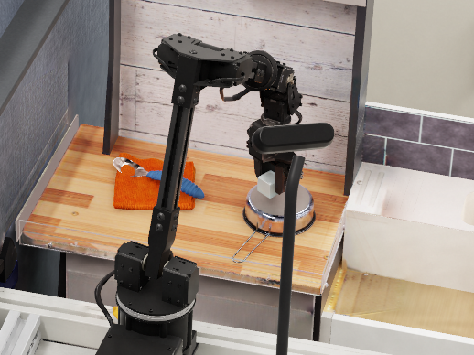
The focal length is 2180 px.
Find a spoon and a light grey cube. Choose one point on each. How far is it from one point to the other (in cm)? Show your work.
Spoon: pixel (117, 165), depth ~ 296.0 cm
Light grey cube: pixel (267, 188), depth ~ 285.1 cm
Gap in the image plane ~ 20.7 cm
Depth gap = 296.0 - 285.1 = 10.9 cm
Total distance = sqrt(gap in the image plane**2 + depth gap**2) = sqrt(20.7**2 + 10.9**2) = 23.4 cm
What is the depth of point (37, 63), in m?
2.894
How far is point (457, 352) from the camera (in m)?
2.848
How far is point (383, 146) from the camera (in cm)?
295.9
